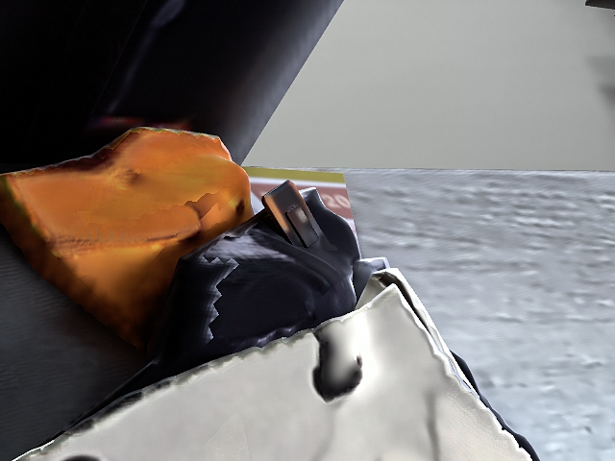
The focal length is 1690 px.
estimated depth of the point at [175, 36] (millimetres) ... 843
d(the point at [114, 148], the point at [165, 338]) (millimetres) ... 123
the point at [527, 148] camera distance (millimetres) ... 2705
